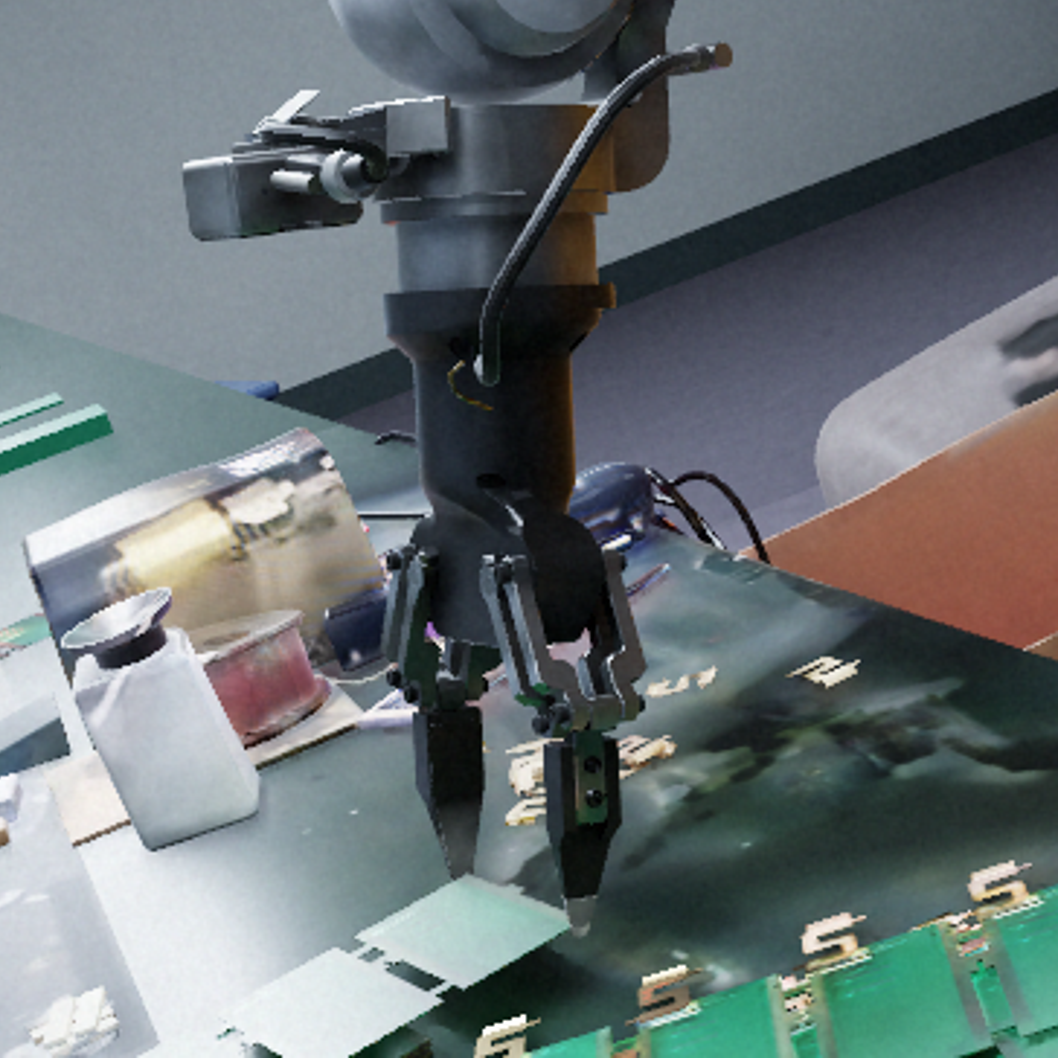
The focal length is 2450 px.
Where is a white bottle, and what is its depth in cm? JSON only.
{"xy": [202, 768], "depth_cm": 100.4}
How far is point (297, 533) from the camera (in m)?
1.197
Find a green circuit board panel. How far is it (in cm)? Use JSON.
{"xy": [469, 917], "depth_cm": 77.6}
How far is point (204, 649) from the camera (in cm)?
111.0
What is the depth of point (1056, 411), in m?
1.828
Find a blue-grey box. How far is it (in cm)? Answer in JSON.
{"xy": [10, 748], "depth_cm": 119.6}
